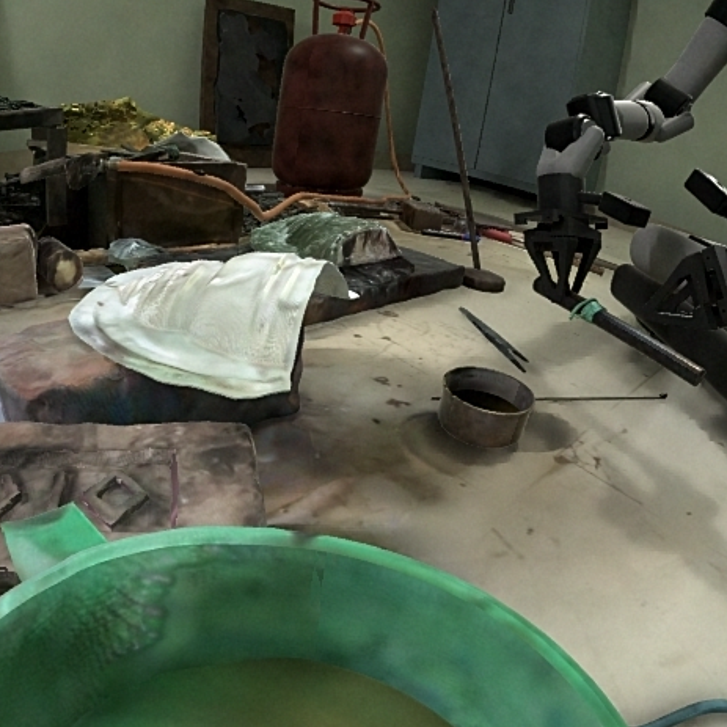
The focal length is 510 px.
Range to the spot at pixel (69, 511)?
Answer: About 4.7 in.
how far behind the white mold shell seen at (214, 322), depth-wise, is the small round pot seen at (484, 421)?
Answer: About 3.3 in.
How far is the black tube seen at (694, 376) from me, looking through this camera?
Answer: About 15.8 in.
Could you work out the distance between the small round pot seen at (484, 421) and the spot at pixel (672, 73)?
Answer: About 28.1 in.
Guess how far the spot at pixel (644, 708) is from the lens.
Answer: About 8.0 in.
